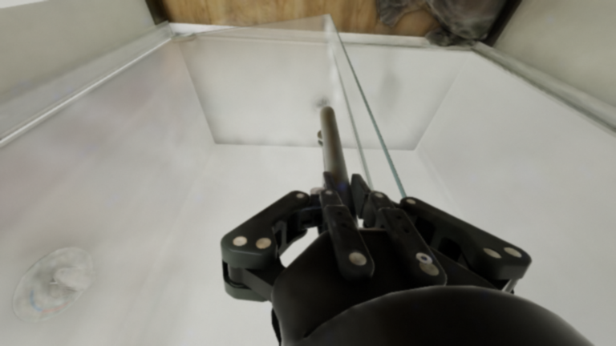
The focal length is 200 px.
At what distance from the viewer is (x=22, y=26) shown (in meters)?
0.463

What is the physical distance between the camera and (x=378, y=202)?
0.119 m

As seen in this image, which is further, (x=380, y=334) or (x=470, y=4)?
(x=470, y=4)

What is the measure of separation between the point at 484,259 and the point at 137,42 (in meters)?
1.150

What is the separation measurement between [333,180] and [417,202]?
0.057 m

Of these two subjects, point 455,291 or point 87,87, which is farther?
point 87,87

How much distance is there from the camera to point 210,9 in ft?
3.038

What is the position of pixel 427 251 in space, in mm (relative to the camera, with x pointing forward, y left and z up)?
(78, -47, -31)

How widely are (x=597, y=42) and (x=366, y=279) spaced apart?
1.101 meters

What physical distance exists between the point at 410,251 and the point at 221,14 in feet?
4.067

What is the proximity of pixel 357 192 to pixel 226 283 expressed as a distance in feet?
0.340

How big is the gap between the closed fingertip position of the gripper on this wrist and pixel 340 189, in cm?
1.4

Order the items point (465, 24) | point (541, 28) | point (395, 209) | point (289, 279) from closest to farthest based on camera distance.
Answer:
point (289, 279) < point (395, 209) < point (541, 28) < point (465, 24)

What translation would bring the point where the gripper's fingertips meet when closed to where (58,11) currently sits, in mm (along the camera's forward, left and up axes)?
(356, 685, 435)

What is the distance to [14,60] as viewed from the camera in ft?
1.478

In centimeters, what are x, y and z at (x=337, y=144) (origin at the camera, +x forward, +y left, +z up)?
(20.0, -2.9, 2.8)

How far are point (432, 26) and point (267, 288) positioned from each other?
133.4cm

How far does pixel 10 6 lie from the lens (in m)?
0.442

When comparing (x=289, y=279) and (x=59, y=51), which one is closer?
(x=289, y=279)

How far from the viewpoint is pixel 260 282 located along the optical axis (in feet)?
0.253

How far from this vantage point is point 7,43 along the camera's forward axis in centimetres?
44.0

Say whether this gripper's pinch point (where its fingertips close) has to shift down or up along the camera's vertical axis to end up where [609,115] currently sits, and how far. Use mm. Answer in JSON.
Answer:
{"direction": "up", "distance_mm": 174}

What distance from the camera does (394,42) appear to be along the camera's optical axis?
1023mm

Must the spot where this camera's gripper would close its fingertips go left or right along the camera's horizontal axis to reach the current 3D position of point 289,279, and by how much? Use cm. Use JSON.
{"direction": "left", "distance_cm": 3.4}

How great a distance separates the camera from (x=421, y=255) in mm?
75

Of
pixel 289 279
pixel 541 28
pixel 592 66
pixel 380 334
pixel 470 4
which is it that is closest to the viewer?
pixel 380 334

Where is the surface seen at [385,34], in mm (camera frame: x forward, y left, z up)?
(1001, -386, 693)
